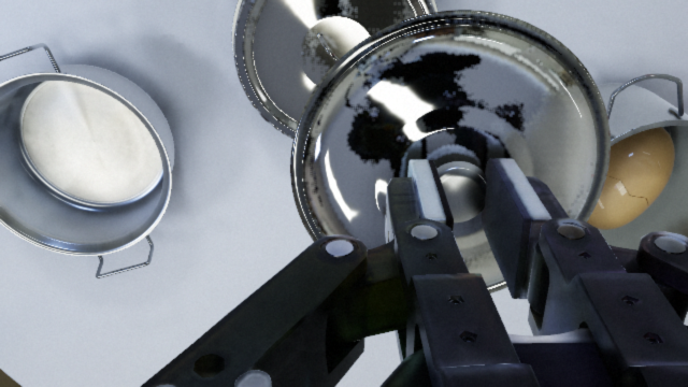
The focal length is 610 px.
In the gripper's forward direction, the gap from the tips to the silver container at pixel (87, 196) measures 16 centimetres.
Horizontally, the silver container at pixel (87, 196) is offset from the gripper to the left.
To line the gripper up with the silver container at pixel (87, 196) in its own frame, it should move 18 centimetres left and 8 centimetres down.
